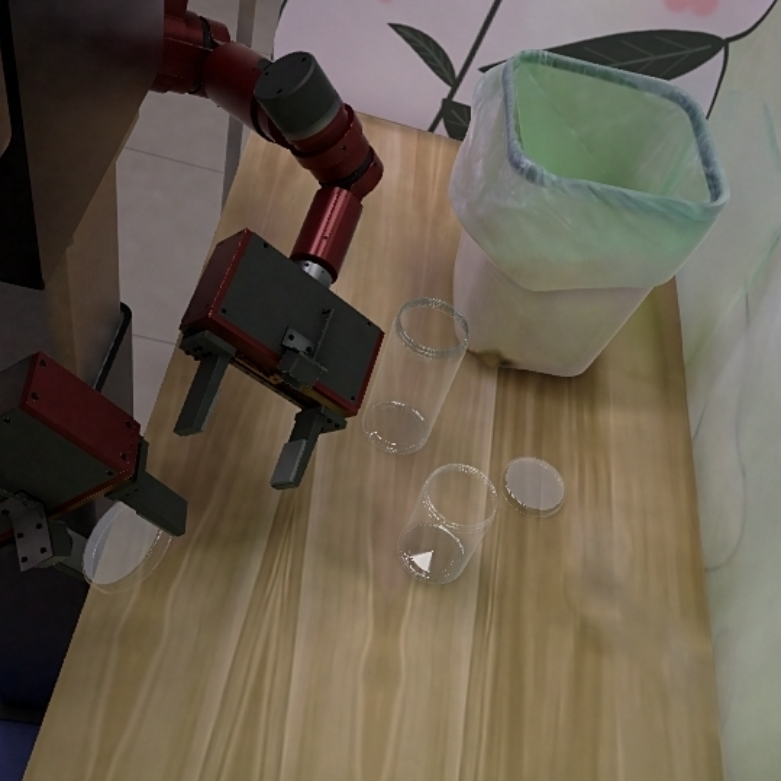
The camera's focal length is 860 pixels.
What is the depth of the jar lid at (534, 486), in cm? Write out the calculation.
Physical size ~ 6.9 cm
Edges: (503, 471), (563, 501)
Size in pixels = sqrt((563 - 503)**2 + (501 - 471)**2) = 67 px
Distance from the camera = focal length * physical size / size in pixels = 860 * 6.9 / 67 = 88.6 cm
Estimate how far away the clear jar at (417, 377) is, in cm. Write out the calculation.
Physical size ~ 7.0 cm
Edges: (379, 364), (450, 388)
Size in pixels = sqrt((450 - 379)**2 + (388 - 364)**2) = 75 px
Distance from the camera = focal length * physical size / size in pixels = 860 * 7.0 / 75 = 80.3 cm
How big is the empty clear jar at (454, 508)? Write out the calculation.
Physical size ~ 12.0 cm
Edges: (418, 580), (475, 468)
Size in pixels = sqrt((475 - 418)**2 + (580 - 468)**2) = 126 px
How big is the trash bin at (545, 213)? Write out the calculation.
Physical size ~ 33.5 cm
Edges: (544, 373), (618, 69)
Size in pixels = sqrt((618 - 544)**2 + (373 - 69)**2) = 313 px
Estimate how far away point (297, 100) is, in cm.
67.1
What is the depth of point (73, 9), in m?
0.484
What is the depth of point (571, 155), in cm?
98.1
